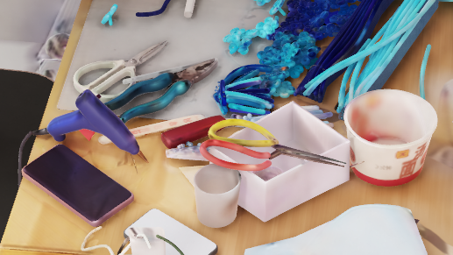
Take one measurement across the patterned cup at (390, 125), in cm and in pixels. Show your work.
Actual size ≈ 13.4 cm
Edges: (390, 89), (390, 186)
Apparent size = 186 − 89 = 97 px
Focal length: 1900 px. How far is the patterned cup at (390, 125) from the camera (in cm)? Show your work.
Depth = focal length × actual size ÷ apparent size = 1900 × 13.4 ÷ 97 = 262.5 cm
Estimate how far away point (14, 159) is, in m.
3.331
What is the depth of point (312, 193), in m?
2.514
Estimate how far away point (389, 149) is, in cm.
247.9
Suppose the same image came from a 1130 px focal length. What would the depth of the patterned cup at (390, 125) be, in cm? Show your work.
Depth = focal length × actual size ÷ apparent size = 1130 × 13.4 ÷ 97 = 156.1 cm
